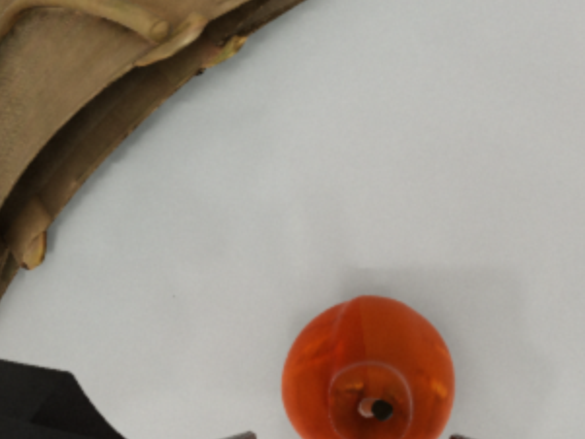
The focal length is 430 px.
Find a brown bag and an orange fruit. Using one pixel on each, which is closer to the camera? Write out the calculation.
Brown bag: pixel (49, 51), depth ≈ 20.4 cm
Orange fruit: pixel (397, 383), depth ≈ 14.8 cm
Comparison: 14.8 < 20.4
Answer: orange fruit
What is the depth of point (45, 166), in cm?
23.5
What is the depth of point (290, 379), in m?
0.179
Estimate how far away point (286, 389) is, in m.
0.182
